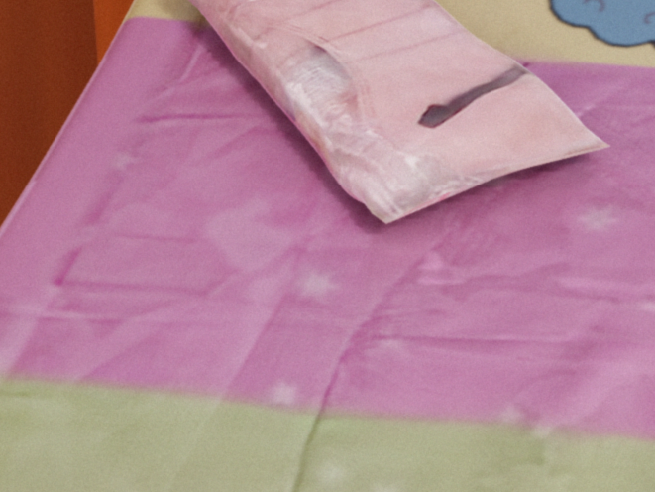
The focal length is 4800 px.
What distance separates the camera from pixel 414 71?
978mm

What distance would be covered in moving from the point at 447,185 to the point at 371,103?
28mm

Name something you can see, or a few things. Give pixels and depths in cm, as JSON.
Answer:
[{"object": "pink packet", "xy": [393, 123], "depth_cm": 96.5}]

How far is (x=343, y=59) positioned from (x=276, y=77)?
0.048ft

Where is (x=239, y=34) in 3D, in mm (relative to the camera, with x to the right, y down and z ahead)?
(-18, -44, 998)

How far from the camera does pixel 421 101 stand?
0.97 meters

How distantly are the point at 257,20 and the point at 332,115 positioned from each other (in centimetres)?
3.7

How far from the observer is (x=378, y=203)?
3.124 feet

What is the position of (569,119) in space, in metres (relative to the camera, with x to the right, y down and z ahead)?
(0.049, -0.025, 0.969)

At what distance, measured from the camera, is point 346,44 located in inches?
38.86

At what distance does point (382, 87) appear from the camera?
3.194ft

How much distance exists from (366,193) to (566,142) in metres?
0.04

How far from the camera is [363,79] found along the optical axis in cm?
97.6

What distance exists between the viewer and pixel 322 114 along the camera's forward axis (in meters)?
0.97

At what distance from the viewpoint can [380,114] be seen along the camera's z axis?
968 millimetres
